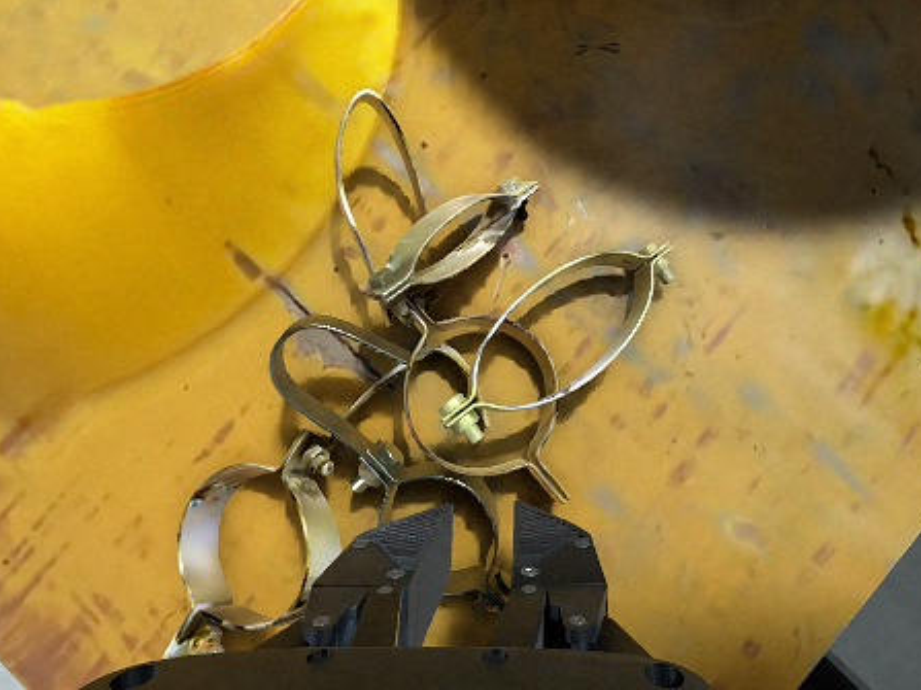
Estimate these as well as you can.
In the pointing direction, the distance still to close between the jaws and the metal pipe clamp seen at x=376, y=470 is 9 mm.
In the gripper's forward direction, the gap from the tips to the spot at x=600, y=1 measures 34 mm.
For alignment with the metal pipe clamp seen at x=376, y=470, the direction of travel is left.
Along the tool axis, the spot at x=112, y=550 sits beyond the tool tip by 36 mm.
In end-effector coordinates, the vertical delta from the gripper's pointing axis to the metal pipe clamp seen at x=376, y=470 is 24 mm up.
